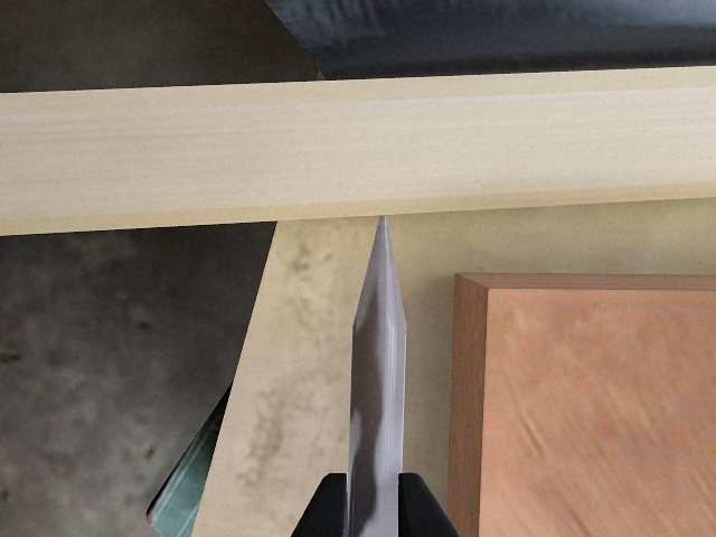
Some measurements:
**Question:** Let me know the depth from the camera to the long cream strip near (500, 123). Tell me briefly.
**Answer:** Around 13.0 centimeters.

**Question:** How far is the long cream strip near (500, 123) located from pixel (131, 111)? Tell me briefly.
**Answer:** 6.5 centimeters

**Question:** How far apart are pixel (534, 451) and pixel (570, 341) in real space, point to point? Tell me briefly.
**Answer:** About 2.3 centimeters apart.

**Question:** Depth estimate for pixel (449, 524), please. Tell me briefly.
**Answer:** It's 8.6 centimeters away.

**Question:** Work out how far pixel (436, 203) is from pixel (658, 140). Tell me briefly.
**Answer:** roughly 4.7 centimeters

